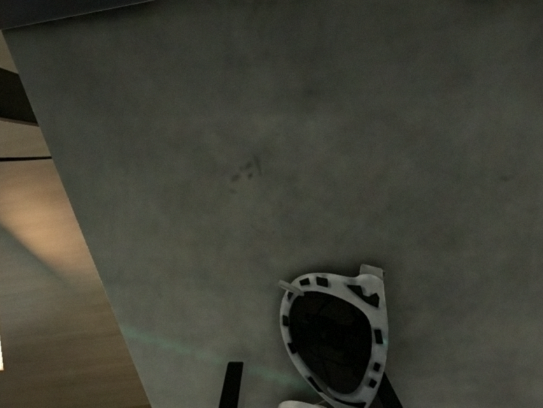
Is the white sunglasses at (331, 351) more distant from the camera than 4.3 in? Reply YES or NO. NO
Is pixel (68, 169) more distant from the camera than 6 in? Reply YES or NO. NO
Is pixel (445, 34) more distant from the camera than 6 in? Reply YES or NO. NO
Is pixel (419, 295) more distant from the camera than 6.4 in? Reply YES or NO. NO
